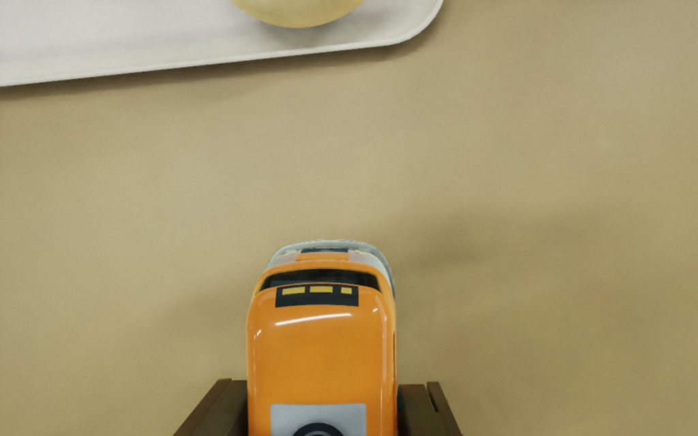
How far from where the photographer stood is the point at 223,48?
219mm

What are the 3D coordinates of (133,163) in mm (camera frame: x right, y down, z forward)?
(-120, -30, 229)

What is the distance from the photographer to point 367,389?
0.384 ft

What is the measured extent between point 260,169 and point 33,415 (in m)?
0.19

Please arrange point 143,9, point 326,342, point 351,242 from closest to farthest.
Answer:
point 326,342 < point 351,242 < point 143,9

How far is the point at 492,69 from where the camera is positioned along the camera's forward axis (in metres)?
0.22

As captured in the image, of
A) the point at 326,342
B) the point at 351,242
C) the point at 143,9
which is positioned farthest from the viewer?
the point at 143,9

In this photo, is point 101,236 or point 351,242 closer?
point 351,242

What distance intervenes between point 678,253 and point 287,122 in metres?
0.23

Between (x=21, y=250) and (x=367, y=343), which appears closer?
(x=367, y=343)

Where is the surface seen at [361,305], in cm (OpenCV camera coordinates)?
(0.4, 2.5, 11.9)

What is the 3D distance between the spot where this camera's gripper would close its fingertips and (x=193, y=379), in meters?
0.11

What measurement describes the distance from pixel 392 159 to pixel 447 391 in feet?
0.44

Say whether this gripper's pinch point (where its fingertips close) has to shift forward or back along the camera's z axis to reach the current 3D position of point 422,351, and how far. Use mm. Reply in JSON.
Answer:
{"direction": "forward", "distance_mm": 69}

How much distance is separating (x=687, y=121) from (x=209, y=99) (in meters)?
0.26

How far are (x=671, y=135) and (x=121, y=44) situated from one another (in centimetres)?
30.5

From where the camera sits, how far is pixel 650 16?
0.729 ft

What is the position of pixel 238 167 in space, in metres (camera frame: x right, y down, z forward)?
(-0.062, -0.028, 0.228)

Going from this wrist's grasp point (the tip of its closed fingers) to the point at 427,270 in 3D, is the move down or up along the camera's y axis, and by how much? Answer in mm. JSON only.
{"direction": "up", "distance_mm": 43}

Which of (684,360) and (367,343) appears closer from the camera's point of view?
(367,343)

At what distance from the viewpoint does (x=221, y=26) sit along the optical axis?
8.76 inches

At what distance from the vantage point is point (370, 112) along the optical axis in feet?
0.74

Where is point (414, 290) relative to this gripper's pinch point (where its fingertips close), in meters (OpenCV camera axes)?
(0.044, -0.031, 0.068)

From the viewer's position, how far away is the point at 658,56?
0.731 feet

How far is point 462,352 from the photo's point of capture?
230 mm

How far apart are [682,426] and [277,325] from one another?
251 millimetres

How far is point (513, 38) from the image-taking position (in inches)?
8.80
